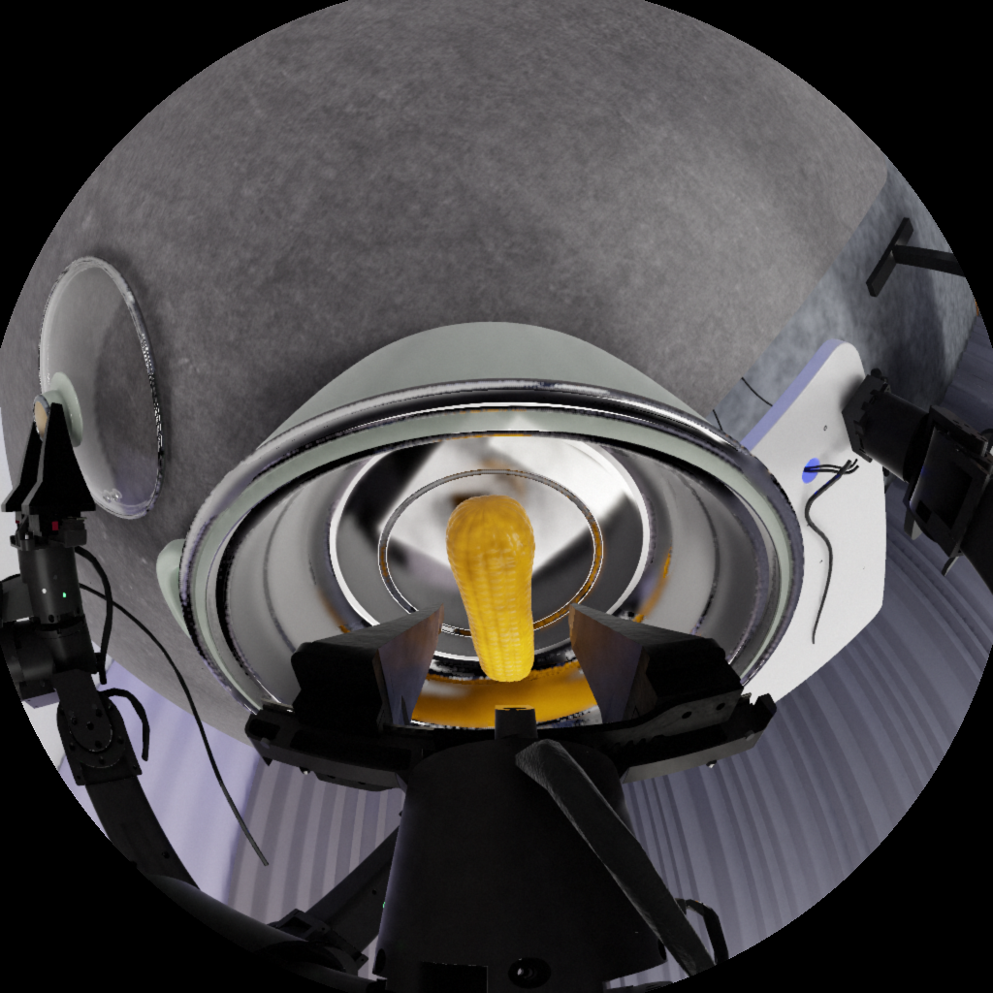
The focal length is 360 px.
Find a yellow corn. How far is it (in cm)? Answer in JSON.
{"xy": [506, 530], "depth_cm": 13.6}
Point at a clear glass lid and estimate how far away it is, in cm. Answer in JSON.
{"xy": [111, 416], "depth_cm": 14.0}
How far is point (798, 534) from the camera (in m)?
0.07
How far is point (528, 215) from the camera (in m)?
0.14
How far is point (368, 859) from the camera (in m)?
0.21
